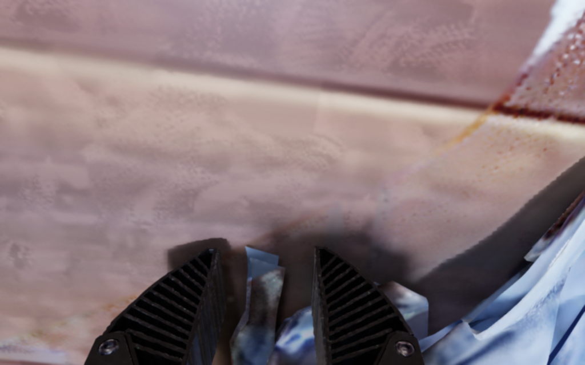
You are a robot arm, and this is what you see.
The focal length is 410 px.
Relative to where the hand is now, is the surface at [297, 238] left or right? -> right
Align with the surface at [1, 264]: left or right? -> left
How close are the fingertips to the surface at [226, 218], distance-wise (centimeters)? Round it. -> about 3 cm
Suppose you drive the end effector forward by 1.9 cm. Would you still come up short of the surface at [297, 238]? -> no
